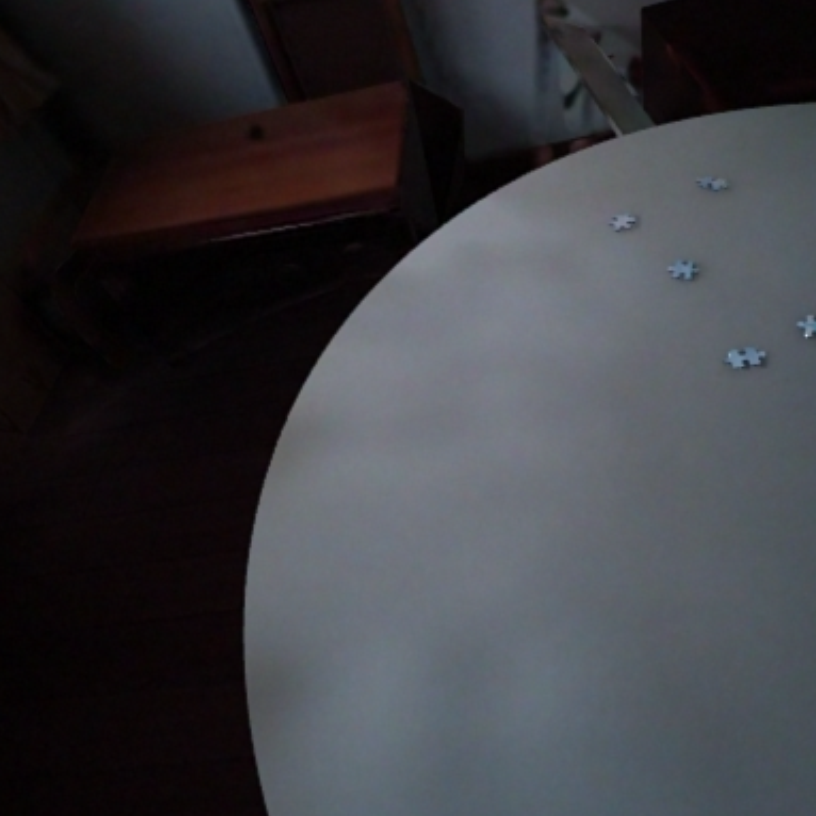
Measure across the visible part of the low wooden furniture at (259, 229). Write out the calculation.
Actual size ≈ 90.6 cm
Endpoints: (51, 276), (459, 185)
Size in the image = √((459 - 51)² + (276 - 185)²) = 418 px
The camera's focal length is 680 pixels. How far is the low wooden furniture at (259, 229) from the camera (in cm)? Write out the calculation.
Depth = focal length · actual size / size in the image = 680 · 90.6 / 418 = 147.4 cm
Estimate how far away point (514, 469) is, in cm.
47.1
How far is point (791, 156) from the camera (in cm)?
62.7
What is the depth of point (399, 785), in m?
0.36
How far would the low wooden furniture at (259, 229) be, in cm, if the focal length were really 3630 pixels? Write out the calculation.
Depth = focal length · actual size / size in the image = 3630 · 90.6 / 418 = 786.8 cm
